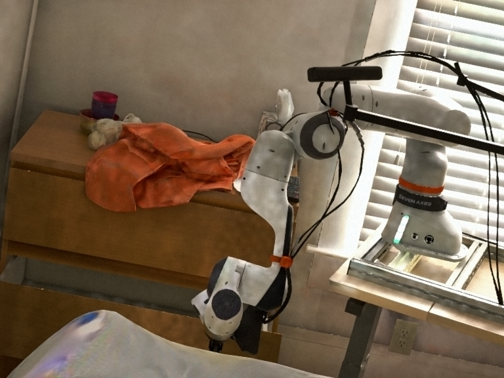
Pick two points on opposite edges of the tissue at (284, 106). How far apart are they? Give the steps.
Actual size ≈ 9.9 cm
Opposite edges: (283, 122), (286, 89)
Apparent size = √((286 - 283)² + (122 - 89)²) = 33 px
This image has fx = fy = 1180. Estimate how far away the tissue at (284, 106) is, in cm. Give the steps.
Distance from the camera = focal length · actual size / apparent size = 1180 · 9.9 / 33 = 354.0 cm
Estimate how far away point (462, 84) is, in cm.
339.1
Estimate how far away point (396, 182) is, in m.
3.59
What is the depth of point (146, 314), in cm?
304.1
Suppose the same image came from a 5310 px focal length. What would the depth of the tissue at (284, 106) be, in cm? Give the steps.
Distance from the camera = focal length · actual size / apparent size = 5310 · 9.9 / 33 = 1593.0 cm
